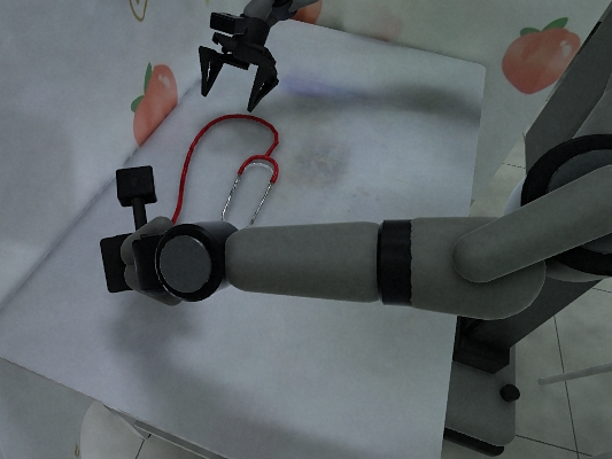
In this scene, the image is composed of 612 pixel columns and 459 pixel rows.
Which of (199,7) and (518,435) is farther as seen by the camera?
(518,435)

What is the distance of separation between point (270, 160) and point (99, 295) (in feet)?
1.215

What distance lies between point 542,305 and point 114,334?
0.839 m

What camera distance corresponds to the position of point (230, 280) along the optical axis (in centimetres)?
32.4

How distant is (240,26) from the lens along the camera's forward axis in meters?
0.622

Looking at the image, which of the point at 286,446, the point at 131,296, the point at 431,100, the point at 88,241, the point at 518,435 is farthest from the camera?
the point at 518,435

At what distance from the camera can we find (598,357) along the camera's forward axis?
142.1 centimetres

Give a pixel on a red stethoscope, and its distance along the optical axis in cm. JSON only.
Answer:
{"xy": [248, 160], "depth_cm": 75.0}

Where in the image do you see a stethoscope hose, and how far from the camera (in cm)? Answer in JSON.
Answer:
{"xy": [184, 170], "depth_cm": 71.7}

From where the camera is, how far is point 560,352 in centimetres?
141.5

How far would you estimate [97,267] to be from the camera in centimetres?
59.3

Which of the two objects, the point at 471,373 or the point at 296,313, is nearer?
the point at 296,313

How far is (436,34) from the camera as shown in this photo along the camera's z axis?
102.5cm

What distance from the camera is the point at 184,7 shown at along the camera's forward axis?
2.472 feet

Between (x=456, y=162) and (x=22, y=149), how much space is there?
0.723m

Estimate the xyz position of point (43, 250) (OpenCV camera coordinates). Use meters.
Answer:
(-0.391, 0.031, 0.588)

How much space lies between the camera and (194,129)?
2.619 ft

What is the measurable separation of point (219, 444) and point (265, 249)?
29.7cm

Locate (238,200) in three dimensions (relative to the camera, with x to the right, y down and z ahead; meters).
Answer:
(-0.117, -0.050, 0.700)
